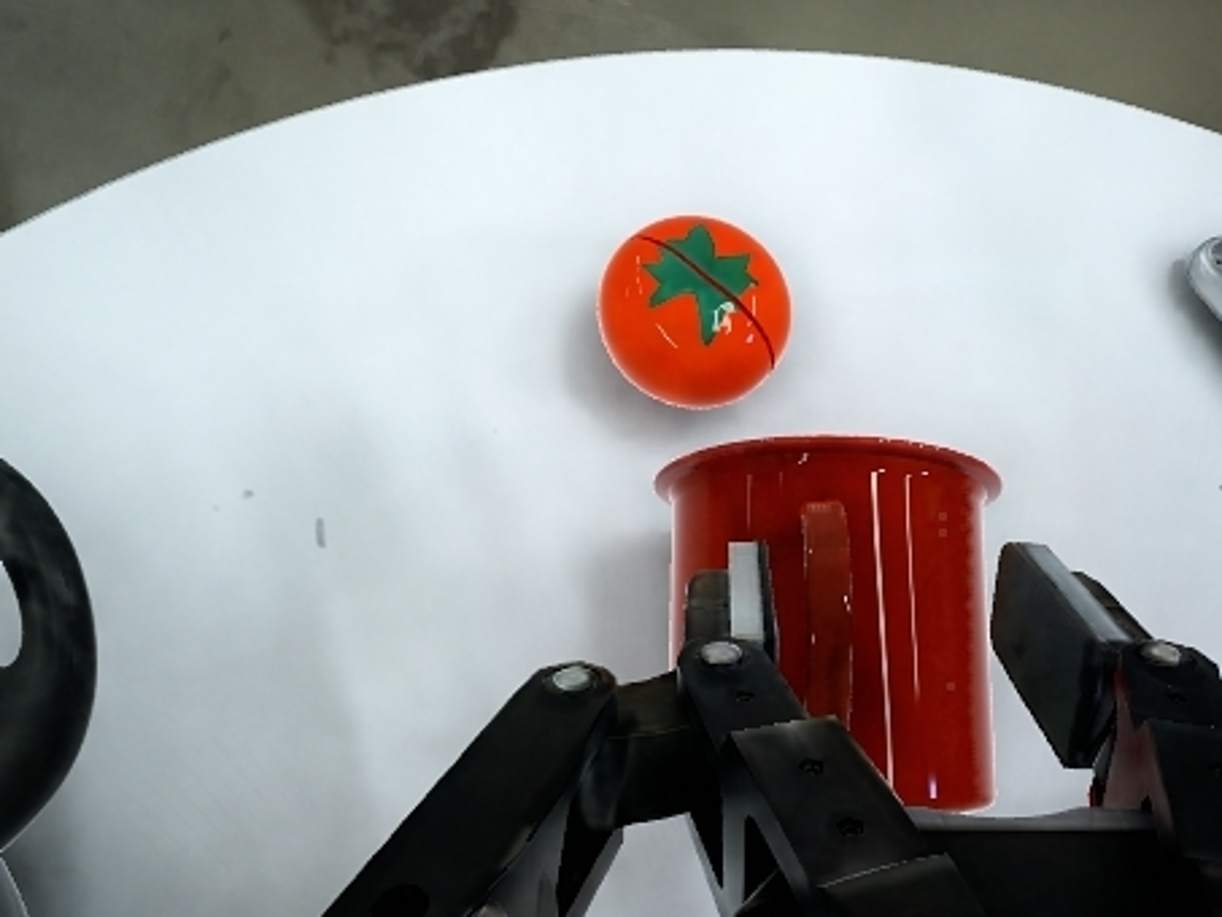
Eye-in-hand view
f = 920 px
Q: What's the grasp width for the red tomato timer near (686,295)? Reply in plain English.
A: The breadth of the red tomato timer near (686,295) is about 57 mm.
